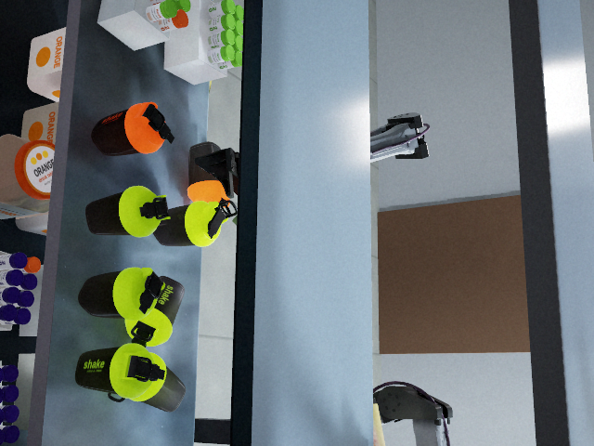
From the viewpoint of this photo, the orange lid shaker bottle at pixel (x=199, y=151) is 144 cm away.
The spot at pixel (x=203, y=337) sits 284 cm from the camera.
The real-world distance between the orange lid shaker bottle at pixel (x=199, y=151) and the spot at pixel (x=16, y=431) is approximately 64 cm.
